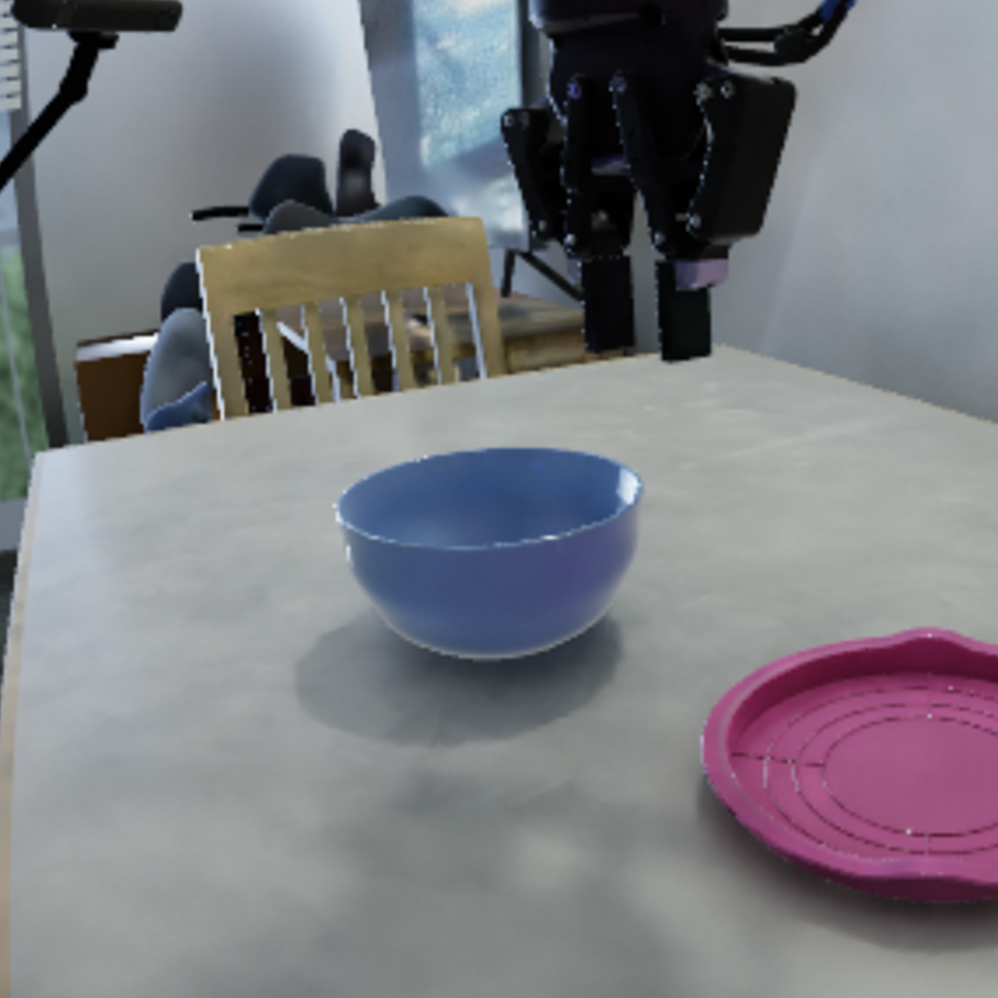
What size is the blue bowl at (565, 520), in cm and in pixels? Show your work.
Physical size: about 13.4 cm
Opposite edges: (346, 553), (637, 553)
Apparent size = 637 - 346 = 291 px
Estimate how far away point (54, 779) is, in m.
0.395
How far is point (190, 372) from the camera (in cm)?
215.0
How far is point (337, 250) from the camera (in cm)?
145.0
